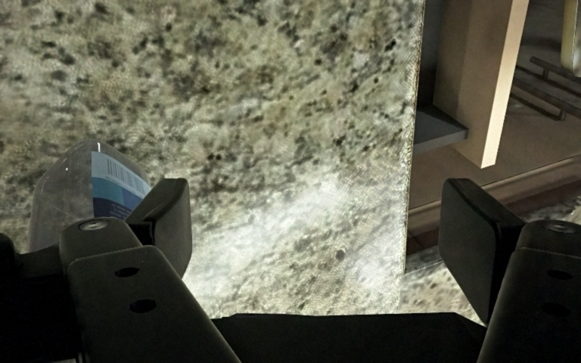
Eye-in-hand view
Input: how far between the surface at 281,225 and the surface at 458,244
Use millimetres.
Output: Around 279 millimeters.
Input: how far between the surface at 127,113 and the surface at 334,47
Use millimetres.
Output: Around 142 millimeters.
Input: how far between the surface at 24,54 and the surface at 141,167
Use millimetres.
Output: Around 95 millimeters.
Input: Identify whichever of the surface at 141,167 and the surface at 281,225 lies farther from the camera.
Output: The surface at 281,225.
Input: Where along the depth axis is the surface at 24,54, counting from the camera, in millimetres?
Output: Around 256 millimeters.
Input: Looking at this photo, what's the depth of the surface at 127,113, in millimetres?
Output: Around 293 millimeters.
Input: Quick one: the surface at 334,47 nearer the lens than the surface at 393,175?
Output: Yep.
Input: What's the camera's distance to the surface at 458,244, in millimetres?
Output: Around 115 millimeters.
